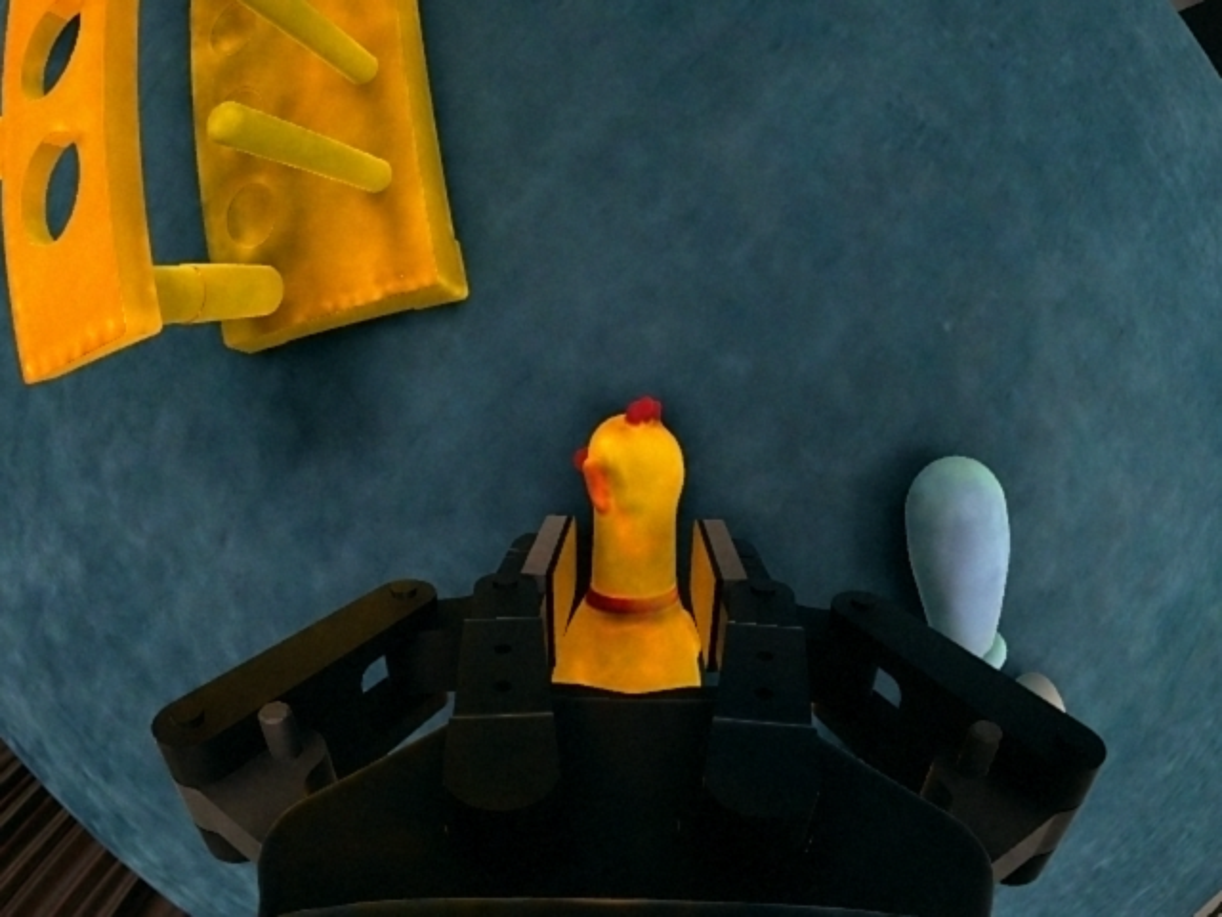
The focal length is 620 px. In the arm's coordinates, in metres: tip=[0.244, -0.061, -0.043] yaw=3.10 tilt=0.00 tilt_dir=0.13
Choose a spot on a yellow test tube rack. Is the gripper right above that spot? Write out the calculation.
Yellow test tube rack: at (298, 197)
Going straight down, the gripper lands at: (634, 556)
Error right in the image ≈ -0.093 m
Error up in the image ≈ 0.094 m
Image right, in the arm's axes = (cos(yaw), sin(yaw)) = (cos(3.10), sin(3.10)) = (-0.999, 0.042)
Image up, in the arm's axes = (-sin(yaw), cos(yaw)) = (-0.042, -0.999)
Move = error right * image right + error up * image up = -0.093 * (-0.999, 0.042) + 0.094 * (-0.042, -0.999) = (0.089, -0.098) m
New position = tip + move = (0.244, -0.061) + (0.089, -0.098) = (0.333, -0.159) m
Distance to move = sqrt(0.089^2 + (-0.098)^2) = 0.132 m
Lined up (within 0.02 m)? 0.132 >= 0.02, so no
